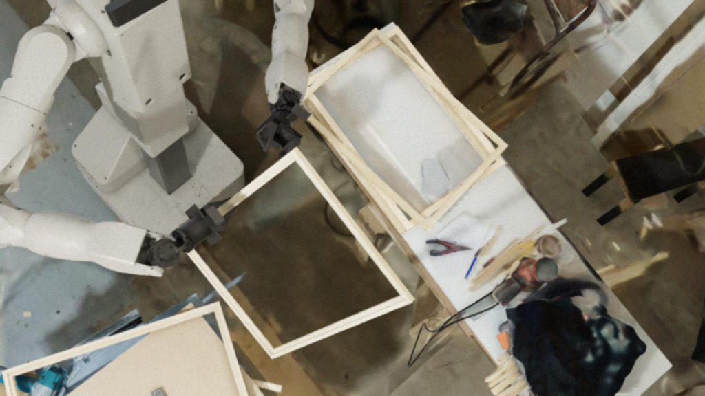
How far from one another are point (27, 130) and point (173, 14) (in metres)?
0.441

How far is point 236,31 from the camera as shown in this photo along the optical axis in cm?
353.3

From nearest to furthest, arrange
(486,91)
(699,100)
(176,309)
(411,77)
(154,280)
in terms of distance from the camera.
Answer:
1. (176,309)
2. (411,77)
3. (699,100)
4. (154,280)
5. (486,91)

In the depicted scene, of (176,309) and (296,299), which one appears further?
(296,299)

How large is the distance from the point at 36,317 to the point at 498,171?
191.9cm

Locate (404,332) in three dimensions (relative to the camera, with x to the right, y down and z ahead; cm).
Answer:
(22.1, 57.1, 315.8)

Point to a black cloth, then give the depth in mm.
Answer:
(584, 343), 2212 mm

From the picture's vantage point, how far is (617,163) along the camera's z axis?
312.3cm

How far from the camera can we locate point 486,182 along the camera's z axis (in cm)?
250.8

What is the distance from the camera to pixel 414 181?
247.5cm

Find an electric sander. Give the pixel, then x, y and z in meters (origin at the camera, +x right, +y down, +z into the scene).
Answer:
(532, 278), at (0.564, 0.251, 2.330)

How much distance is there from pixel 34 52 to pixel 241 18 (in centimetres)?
191.4

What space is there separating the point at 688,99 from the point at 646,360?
113.5 cm

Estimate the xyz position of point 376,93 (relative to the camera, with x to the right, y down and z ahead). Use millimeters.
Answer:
(82, -361, 2557)

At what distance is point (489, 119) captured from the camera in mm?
3540

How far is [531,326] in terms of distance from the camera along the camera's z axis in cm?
225.9

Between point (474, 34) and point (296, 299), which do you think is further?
point (474, 34)

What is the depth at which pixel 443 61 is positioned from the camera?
3614 mm

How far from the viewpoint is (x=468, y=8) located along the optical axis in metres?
3.286
